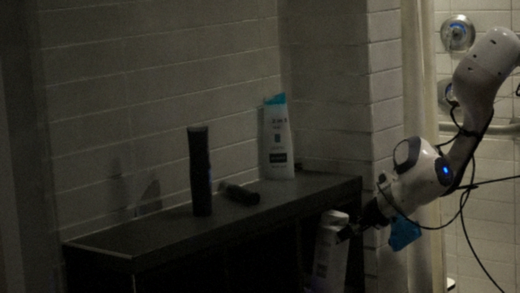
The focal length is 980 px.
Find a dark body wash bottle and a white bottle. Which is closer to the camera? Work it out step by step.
Dark body wash bottle: pixel (200, 190), depth: about 215.2 cm
White bottle: pixel (281, 140), depth: about 246.6 cm
Depths: 215.2 < 246.6
Closer: dark body wash bottle
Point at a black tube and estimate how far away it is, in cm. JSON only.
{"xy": [231, 188], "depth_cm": 232.7}
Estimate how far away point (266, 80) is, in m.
2.496
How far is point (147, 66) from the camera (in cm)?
217.8
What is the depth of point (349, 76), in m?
2.452
